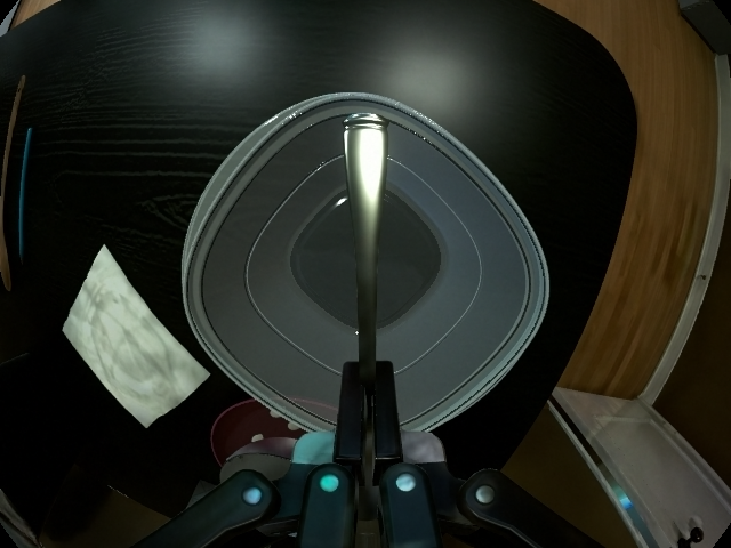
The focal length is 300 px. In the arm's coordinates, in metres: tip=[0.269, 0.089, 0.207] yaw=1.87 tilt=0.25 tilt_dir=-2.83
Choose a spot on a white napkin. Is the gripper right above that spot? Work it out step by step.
White napkin: pixel (150, 384)
Where the gripper would land: (366, 279)
Gap right in the image ≈ -0.225 m
Gap up in the image ≈ -0.116 m
Image right, in the arm's axes = (cos(yaw), sin(yaw)) = (cos(1.87), sin(1.87)) = (-0.295, 0.956)
Image up, in the arm's axes = (-sin(yaw), cos(yaw)) = (-0.956, -0.295)
Move = gap right × image right + gap up × image up = -0.225 × (-0.295, 0.956) + (-0.116) × (-0.956, -0.295) = (0.177, -0.181) m
Goal = tip + move = (0.269, 0.089) + (0.177, -0.181) = (0.446, -0.092) m
Length of the move = √(0.177² + (-0.181)²) = 0.253 m
Lined up (within 0.02 m)? 0.253 ≥ 0.02, so no
